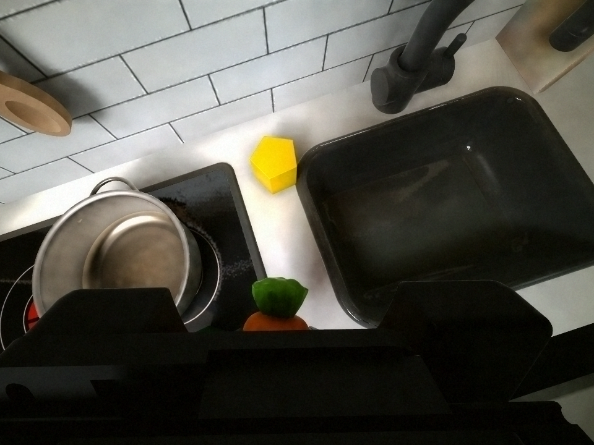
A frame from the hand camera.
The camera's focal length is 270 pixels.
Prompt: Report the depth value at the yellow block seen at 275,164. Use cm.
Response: The depth is 22.6 cm.

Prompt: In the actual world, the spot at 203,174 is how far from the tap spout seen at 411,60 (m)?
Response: It comes to 0.203 m.

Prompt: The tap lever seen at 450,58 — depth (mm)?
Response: 251 mm or so.

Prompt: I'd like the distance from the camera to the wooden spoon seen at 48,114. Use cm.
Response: About 15.6 cm.

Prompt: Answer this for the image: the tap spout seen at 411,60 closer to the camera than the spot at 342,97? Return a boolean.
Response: true

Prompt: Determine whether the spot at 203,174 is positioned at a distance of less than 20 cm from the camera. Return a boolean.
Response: false

